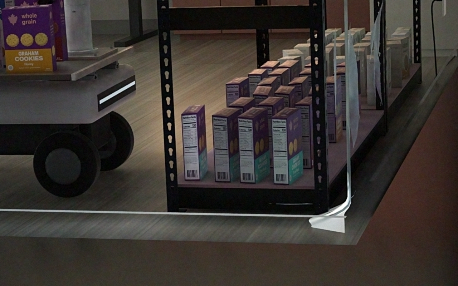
[INFO] the purple box at (37, 30) width (real) (m): 0.14
